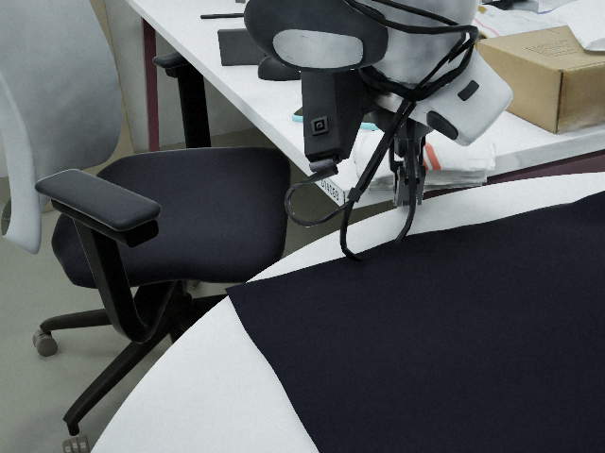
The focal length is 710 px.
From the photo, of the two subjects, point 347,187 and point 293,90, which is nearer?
point 347,187

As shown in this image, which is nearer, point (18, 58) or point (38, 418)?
point (18, 58)

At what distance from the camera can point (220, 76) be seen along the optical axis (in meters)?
1.195

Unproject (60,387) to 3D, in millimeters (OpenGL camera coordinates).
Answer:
(-563, -375, -1656)

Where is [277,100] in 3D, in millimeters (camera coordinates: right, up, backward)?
(-37, 189, -1063)

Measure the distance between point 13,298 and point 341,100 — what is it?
1.657m

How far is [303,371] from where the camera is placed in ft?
1.648

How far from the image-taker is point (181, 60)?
1.612 m

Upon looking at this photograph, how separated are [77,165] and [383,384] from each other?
1.118 m

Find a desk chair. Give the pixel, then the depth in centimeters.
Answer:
(166, 226), 125.7 centimeters

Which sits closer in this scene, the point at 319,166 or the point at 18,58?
the point at 319,166

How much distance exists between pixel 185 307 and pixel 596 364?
3.926ft

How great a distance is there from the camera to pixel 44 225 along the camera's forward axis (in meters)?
2.406

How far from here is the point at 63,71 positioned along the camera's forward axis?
129.1cm

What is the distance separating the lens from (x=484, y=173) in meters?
0.773

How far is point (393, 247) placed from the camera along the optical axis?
63.7cm

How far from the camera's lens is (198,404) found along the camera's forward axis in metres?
0.486

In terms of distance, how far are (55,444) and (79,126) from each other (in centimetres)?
66.8
